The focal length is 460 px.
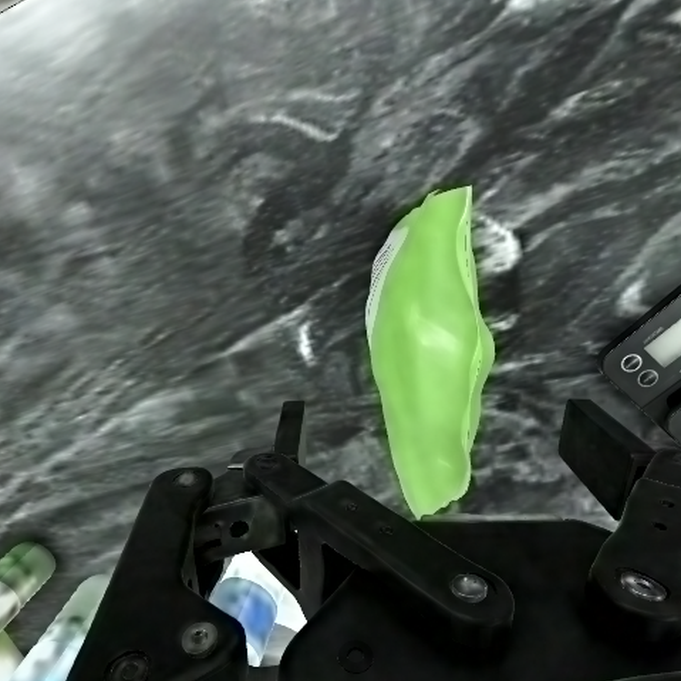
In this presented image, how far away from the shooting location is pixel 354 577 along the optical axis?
0.253 feet

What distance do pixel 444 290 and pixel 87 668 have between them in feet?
0.565

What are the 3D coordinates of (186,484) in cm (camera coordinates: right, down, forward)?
(-3.5, 3.3, 10.0)

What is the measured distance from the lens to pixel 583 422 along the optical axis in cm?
14.1

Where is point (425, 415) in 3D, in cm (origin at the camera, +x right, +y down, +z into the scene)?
(4.0, 3.6, 21.3)

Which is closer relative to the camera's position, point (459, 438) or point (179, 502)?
point (179, 502)

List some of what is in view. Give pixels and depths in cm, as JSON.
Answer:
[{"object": "green snack bag", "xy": [432, 380], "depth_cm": 20.6}]

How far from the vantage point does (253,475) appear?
0.339 feet

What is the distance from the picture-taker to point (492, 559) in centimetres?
8.1

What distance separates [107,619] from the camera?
6.5 cm

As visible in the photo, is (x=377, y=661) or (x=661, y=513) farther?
(x=661, y=513)

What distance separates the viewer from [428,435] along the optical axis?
0.713 ft

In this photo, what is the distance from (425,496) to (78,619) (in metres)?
0.462

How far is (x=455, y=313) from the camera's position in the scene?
19.6 centimetres

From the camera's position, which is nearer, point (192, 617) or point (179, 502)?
point (192, 617)

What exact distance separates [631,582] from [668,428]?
1.204 ft

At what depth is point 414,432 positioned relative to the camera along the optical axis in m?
0.225

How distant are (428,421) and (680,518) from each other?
5.24 inches
